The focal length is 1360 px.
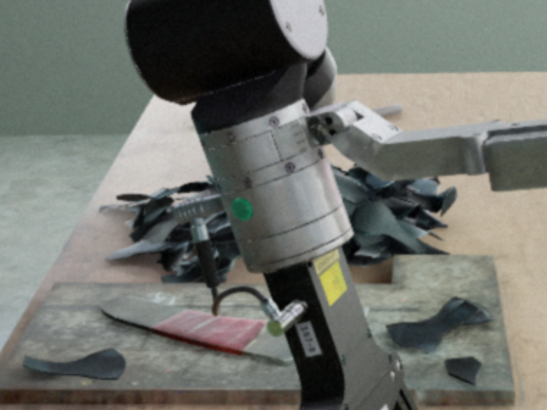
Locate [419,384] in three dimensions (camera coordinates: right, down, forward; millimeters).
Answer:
(116, 143, 1073)

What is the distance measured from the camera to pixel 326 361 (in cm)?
66.9

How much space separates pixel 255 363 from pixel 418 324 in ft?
0.49

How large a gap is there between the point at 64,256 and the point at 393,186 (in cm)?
34.8

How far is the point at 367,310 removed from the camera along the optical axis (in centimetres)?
120.7

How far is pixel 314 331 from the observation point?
0.67 metres

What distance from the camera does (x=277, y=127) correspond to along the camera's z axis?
0.65m

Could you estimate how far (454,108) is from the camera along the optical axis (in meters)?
1.90

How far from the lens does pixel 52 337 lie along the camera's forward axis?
46.69 inches

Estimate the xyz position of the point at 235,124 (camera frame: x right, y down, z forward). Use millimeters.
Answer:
(-18, -38, 646)

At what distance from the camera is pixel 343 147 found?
64.2 cm

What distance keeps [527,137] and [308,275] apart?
13.1cm

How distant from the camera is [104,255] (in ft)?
4.62
